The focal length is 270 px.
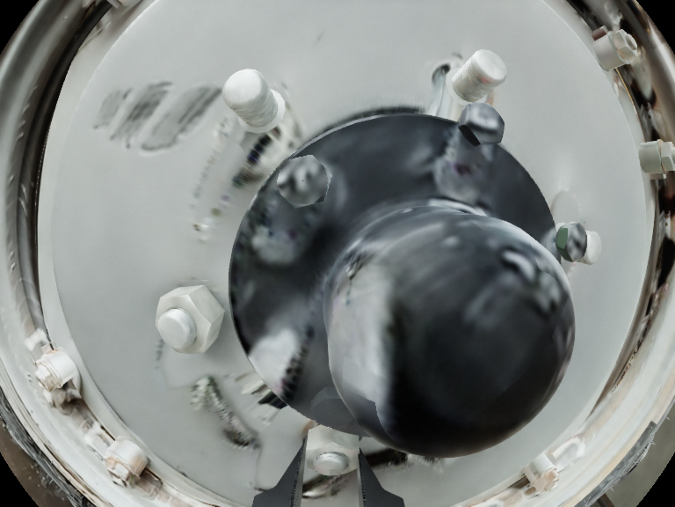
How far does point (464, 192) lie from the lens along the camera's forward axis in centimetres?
6.0

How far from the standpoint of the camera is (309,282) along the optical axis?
0.063 m

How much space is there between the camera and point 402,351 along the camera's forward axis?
30 millimetres

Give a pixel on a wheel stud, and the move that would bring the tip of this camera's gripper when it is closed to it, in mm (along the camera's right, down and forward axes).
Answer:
(242, 92), offset (-22, -118, -32)

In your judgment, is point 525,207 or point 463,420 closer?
point 463,420

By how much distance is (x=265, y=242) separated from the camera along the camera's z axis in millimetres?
62

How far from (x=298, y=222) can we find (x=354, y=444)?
82 mm

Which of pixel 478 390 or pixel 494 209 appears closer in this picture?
pixel 478 390

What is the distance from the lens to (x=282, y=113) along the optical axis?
7.7 centimetres

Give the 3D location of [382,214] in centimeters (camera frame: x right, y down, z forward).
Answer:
(1.0, -0.9, 5.9)

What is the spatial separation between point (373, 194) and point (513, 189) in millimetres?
39

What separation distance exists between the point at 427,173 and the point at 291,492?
97 millimetres

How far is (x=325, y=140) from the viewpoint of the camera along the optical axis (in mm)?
59

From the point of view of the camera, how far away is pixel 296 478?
65 millimetres

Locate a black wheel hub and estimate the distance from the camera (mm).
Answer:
[417,304], 30 mm

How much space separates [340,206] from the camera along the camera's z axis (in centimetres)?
6.1

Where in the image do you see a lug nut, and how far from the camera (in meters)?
[211,310], 0.078 meters

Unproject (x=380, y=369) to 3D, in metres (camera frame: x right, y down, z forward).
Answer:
(0.005, 0.014, 0.031)
